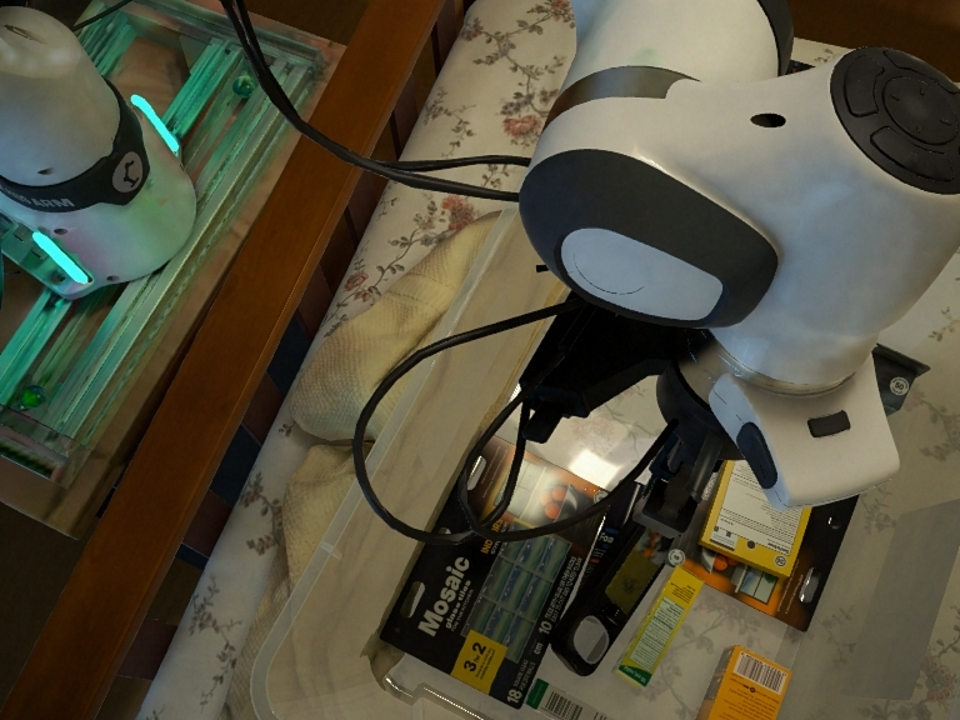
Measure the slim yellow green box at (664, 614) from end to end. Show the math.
True size ≈ 10.4 cm
Edge pixels: (626, 682), (689, 572)
Size in pixels = √((689 − 626)² + (682 − 572)²) = 127 px
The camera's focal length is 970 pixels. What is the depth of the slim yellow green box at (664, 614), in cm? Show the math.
Depth = focal length × true size / size in pixels = 970 × 10.4 / 127 = 79.4 cm
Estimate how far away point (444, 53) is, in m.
1.070
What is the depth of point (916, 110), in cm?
35.8
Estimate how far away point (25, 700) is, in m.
0.709
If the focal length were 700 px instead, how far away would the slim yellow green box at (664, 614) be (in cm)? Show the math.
Depth = focal length × true size / size in pixels = 700 × 10.4 / 127 = 57.3 cm
